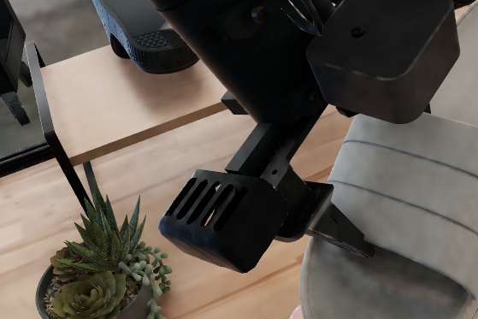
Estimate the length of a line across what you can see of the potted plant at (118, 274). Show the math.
Physical size ≈ 10.3 cm
Edge pixels: (66, 247), (152, 293)
Size in pixels = √((152 − 66)² + (293 − 247)²) = 98 px
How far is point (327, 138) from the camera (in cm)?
78.6
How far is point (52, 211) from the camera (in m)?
0.764
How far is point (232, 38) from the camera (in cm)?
22.4
